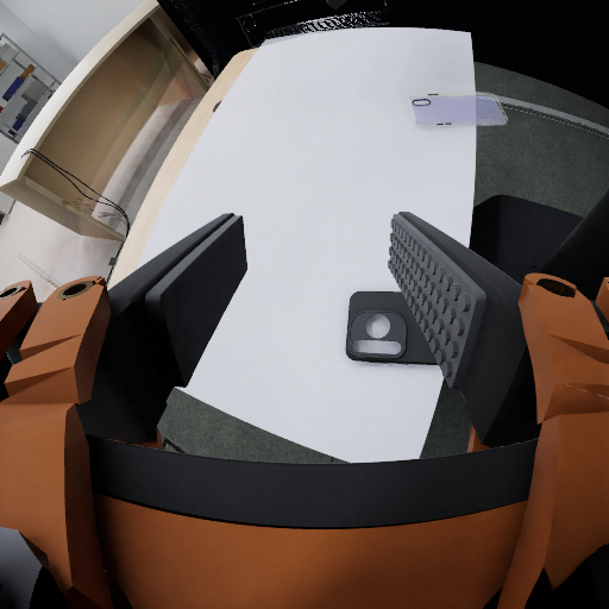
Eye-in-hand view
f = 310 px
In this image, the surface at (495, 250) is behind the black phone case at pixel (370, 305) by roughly 9 inches.
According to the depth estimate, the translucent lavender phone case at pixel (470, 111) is 15 inches from the camera.
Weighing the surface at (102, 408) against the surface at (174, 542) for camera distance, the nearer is the surface at (174, 542).
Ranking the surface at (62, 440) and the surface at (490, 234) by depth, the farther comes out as the surface at (490, 234).
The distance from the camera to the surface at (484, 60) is 44 inches.
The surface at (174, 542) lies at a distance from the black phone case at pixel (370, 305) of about 13 inches.
